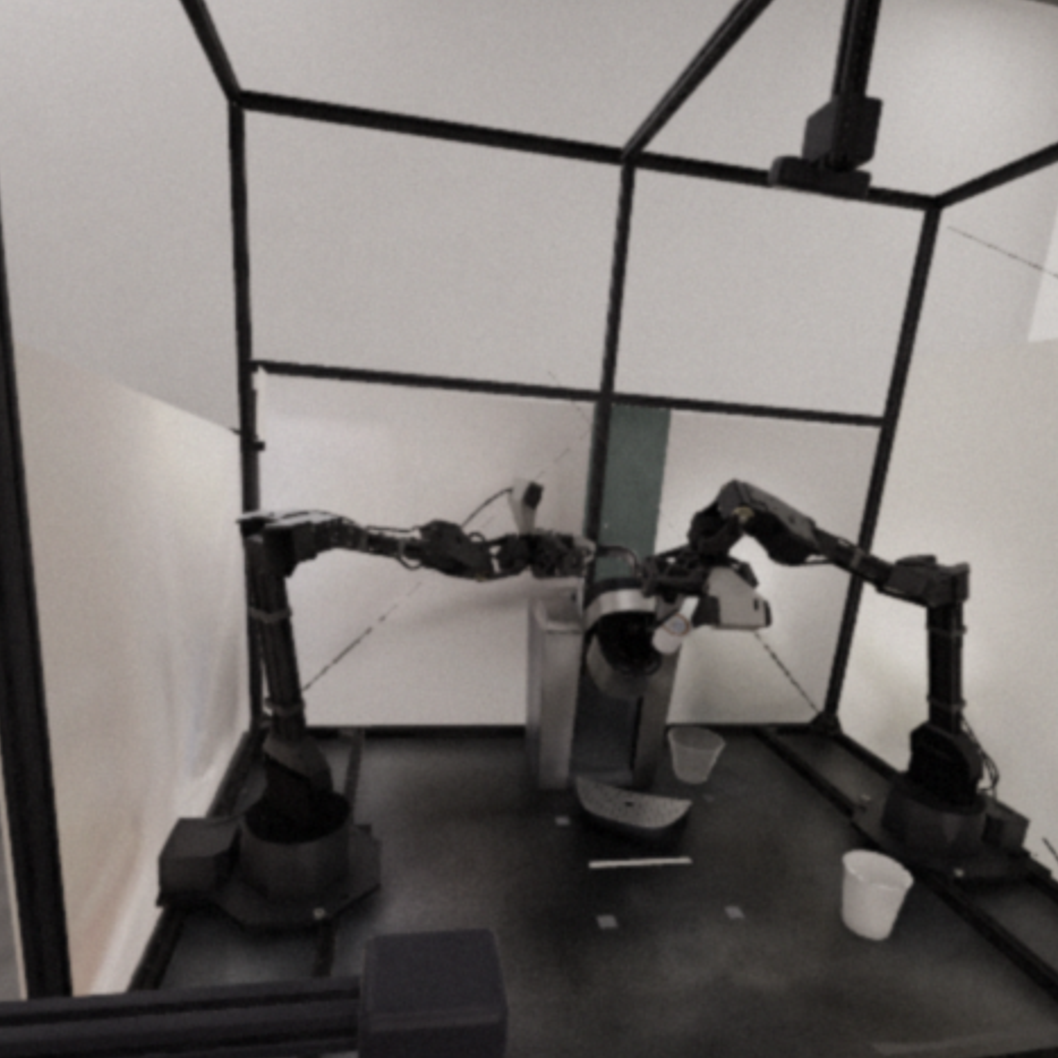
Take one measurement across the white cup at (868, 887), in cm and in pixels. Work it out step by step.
Real span ≈ 10.0 cm
Edge pixels: (851, 928), (883, 856)
Span in the image = sqrt((883 - 851)^2 + (928 - 856)^2) = 79 px
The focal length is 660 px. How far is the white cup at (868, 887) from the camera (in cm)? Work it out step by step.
Depth = focal length * real span / span in the image = 660 * 10.0 / 79 = 83.5 cm
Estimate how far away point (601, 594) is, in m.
1.03
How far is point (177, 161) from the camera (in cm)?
189.1
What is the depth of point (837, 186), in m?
0.58
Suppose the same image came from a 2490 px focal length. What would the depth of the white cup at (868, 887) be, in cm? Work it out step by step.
Depth = focal length * real span / span in the image = 2490 * 10.0 / 79 = 315.2 cm
